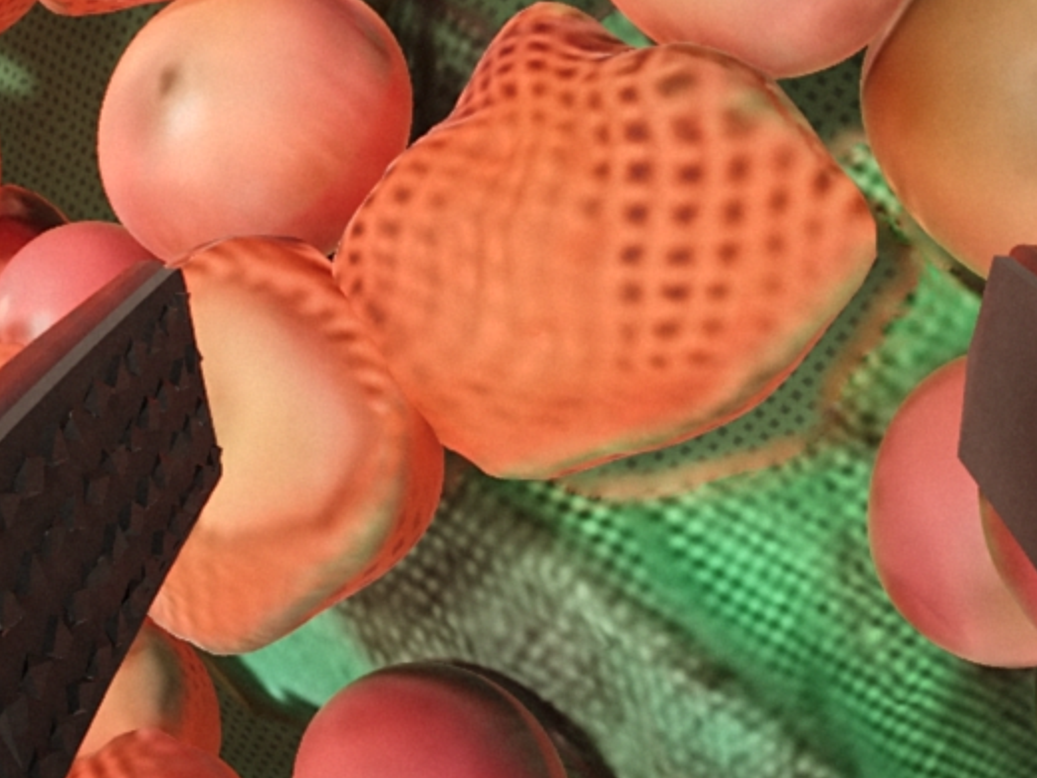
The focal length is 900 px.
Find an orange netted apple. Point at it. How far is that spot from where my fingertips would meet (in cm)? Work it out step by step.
Where the fingertips would meet: at (594, 363), depth ≈ 9.1 cm
Orange netted apple: at (713, 235), depth ≈ 16.9 cm
Forward = object depth − fingertip depth = 16.9 − 9.1 = 7.8 cm
Right of the fingertips ≈ 2.5 cm
Down from the fingertips ≈ -2.7 cm
Total distance = √(forward² + right² + down²) = √(7.8² + 2.5² + (-2.7)²) = 8.6 cm
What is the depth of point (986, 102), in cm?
14.9
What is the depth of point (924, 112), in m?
0.162
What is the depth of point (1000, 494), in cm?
8.5
